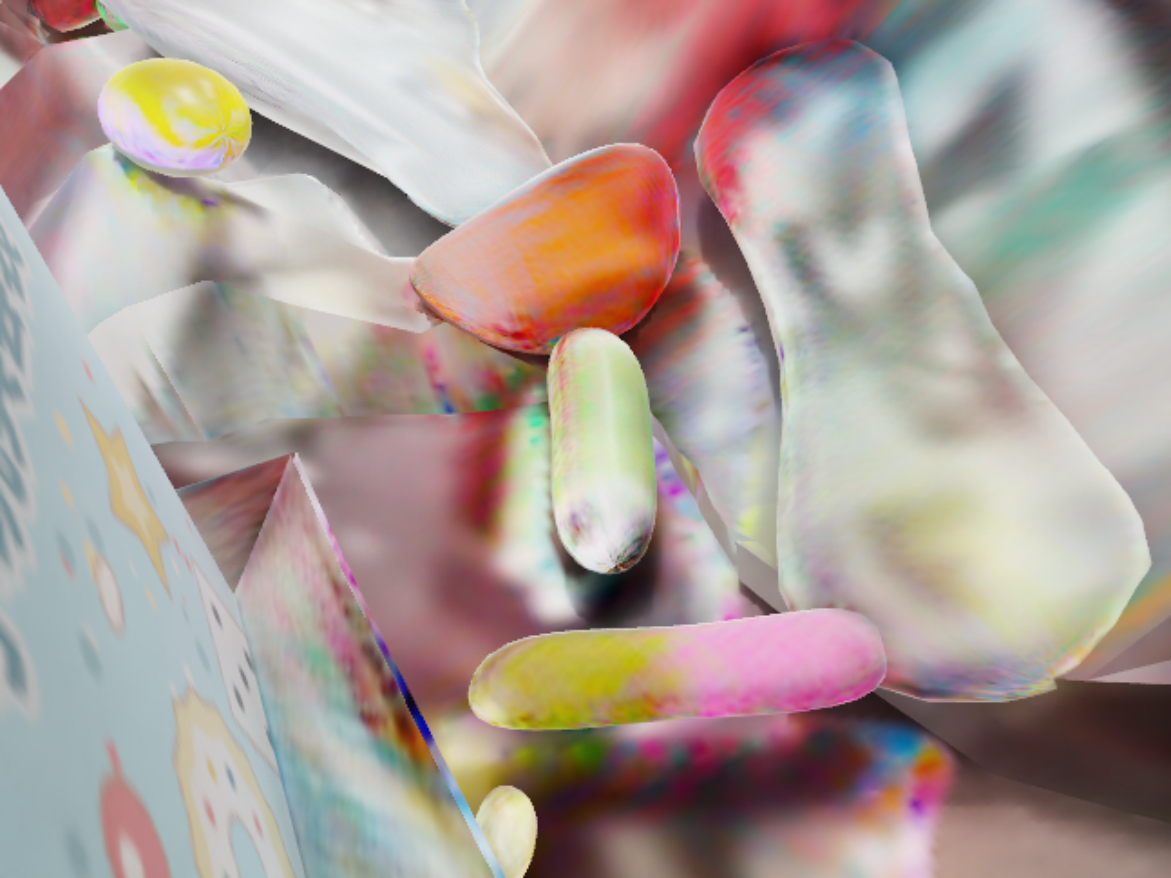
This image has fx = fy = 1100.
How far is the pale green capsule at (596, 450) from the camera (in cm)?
12.0
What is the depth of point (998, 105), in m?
0.117
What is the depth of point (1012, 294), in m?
0.108
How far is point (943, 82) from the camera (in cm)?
12.6
